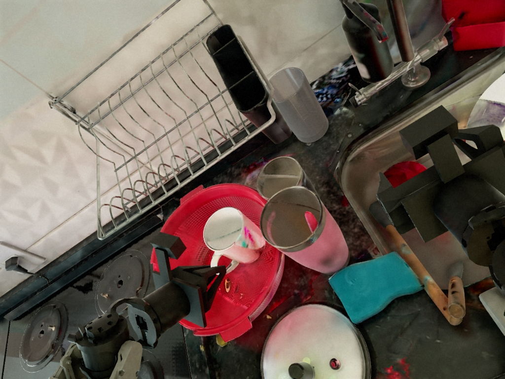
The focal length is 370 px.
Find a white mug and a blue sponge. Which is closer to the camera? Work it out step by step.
White mug: pixel (223, 232), depth: about 68.3 cm
Blue sponge: pixel (389, 272), depth: about 54.3 cm
Compare the depths: 54.3 < 68.3
Closer: blue sponge
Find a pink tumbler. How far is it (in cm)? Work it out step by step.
Position in the image: (274, 228)
Edge pixels: (280, 251), (331, 215)
Apparent span = sqrt((331 - 280)^2 + (251 - 215)^2) = 62 px
Real span: about 8.6 cm
Depth = focal length * real span / apparent span = 370 * 8.6 / 62 = 51.3 cm
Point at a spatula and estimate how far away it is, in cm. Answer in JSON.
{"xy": [453, 289], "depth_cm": 47.8}
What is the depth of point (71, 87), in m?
0.62
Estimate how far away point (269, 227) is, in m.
0.53
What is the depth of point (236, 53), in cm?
56.2
